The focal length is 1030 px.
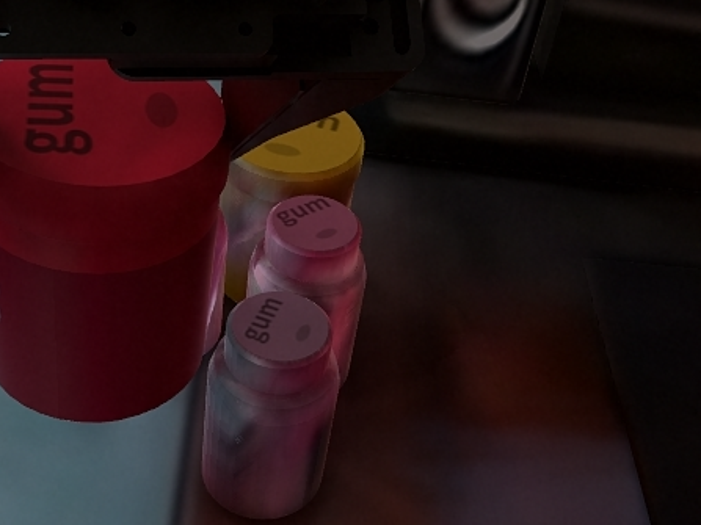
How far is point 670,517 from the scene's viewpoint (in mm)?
427

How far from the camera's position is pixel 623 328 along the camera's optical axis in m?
0.510

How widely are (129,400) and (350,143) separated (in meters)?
0.198

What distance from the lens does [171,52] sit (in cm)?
17.6

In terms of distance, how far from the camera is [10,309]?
263mm

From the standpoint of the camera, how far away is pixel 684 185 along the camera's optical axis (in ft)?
1.973

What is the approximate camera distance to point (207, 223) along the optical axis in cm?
26.4

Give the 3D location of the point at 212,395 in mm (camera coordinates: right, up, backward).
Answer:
(-49, -47, -370)

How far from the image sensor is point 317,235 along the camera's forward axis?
15.75 inches

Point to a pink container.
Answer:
[261, 438]

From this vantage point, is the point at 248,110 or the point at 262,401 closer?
the point at 248,110

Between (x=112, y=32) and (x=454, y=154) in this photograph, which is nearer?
(x=112, y=32)

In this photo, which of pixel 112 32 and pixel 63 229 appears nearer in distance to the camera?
pixel 112 32

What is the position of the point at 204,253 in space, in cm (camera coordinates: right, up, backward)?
(-3.8, 0.3, -27.0)

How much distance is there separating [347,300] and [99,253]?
0.177 m

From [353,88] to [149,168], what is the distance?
5.7 centimetres

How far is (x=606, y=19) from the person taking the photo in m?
0.601

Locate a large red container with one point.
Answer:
[140,317]
